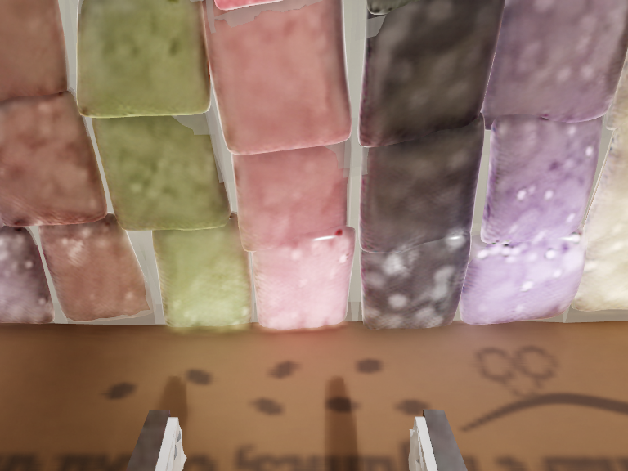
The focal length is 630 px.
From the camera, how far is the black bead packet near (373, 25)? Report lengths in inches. It's about 7.5 in away.
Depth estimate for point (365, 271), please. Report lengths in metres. Its depth is about 0.244 m.
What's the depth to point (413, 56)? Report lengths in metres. I'd estimate 0.189 m.
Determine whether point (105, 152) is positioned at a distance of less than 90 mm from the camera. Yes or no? no
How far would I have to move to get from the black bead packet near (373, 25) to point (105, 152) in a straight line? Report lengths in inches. About 3.8 in, straight-line.
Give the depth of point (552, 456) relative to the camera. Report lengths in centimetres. Approximately 21.5 cm.
